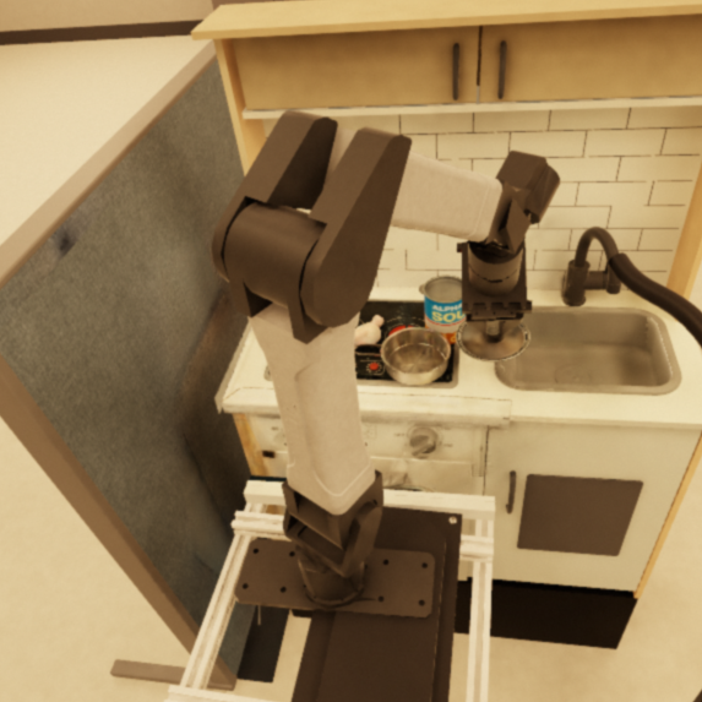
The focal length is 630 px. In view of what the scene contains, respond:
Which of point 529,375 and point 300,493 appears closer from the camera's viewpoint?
point 300,493

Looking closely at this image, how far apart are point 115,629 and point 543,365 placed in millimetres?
1072

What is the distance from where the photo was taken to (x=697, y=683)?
116.1 cm

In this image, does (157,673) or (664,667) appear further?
(157,673)

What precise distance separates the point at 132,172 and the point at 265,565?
2.018 feet

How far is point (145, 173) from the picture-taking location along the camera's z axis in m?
0.978

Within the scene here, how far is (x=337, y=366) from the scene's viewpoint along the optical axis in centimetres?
45.4

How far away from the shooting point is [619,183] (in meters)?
0.865

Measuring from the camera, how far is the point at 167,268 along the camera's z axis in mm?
1035

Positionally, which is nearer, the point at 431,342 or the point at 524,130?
the point at 524,130

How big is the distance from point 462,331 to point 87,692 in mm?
1078

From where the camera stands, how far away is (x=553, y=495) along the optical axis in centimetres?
91.7

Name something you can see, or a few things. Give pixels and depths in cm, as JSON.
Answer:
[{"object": "silver pot", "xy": [423, 358], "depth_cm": 90.1}, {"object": "stove knob", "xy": [425, 445], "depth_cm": 85.8}, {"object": "white door", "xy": [608, 488], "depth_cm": 88.6}]

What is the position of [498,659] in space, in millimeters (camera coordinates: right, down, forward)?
(292, 613, 1232)

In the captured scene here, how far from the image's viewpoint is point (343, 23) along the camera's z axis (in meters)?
0.686

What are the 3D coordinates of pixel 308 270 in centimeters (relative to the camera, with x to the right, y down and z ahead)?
(-2.5, -4.7, 36.6)

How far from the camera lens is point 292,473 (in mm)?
537

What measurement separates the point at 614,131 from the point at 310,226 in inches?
24.10
